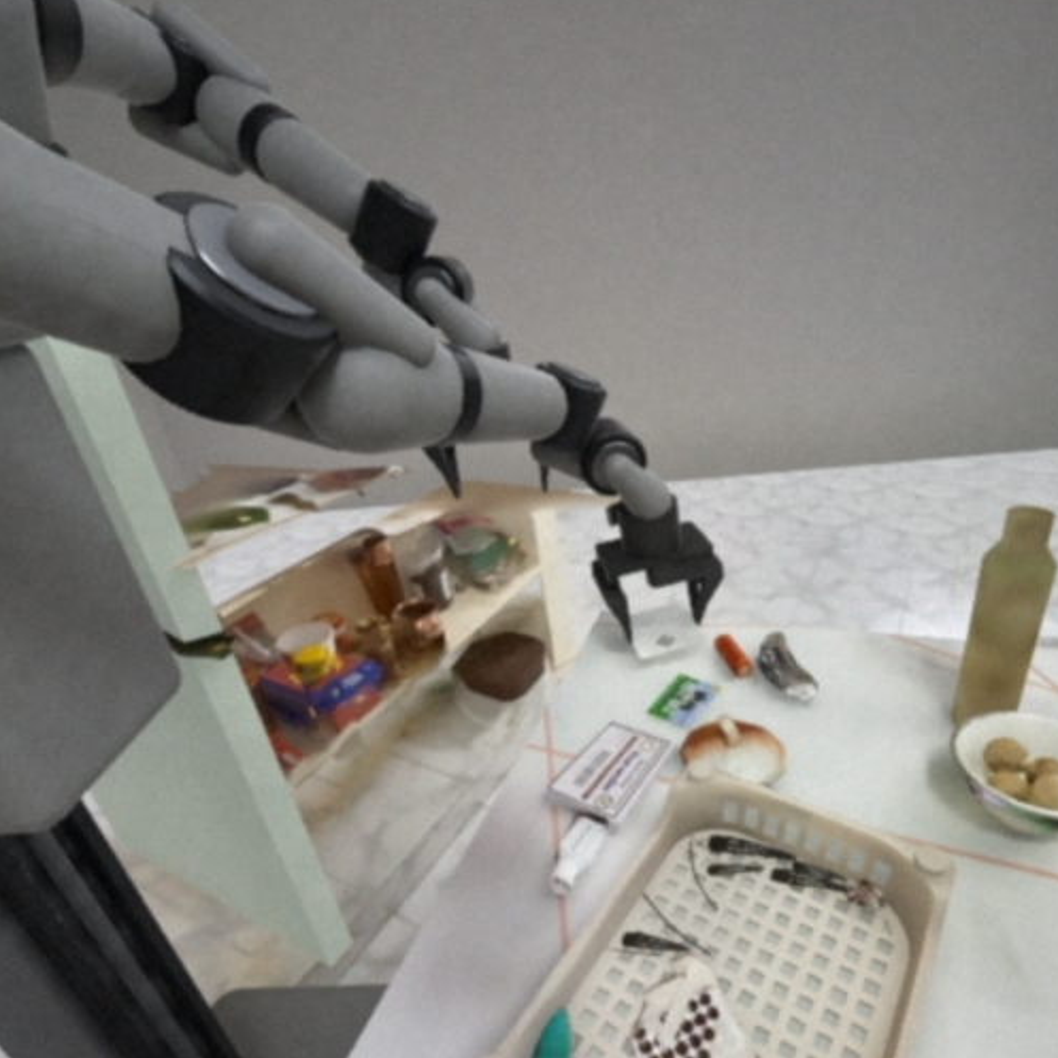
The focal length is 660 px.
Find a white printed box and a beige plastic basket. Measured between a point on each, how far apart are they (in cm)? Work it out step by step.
White printed box: at (622, 767), depth ≈ 53.4 cm
Beige plastic basket: at (690, 807), depth ≈ 47.6 cm
Difference across the image ≈ 4.7 cm
Depth difference = 53.4 - 47.6 = 5.8 cm
Distance = √(difference across the image² + depth difference²) = √(4.7² + 5.8²) = 7.5 cm
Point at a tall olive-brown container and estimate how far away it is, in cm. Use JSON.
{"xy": [1003, 656], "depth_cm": 49.4}
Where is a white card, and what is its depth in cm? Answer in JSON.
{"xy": [646, 622], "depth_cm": 70.1}
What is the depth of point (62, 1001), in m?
0.561
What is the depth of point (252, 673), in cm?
110.1
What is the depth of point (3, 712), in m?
0.388
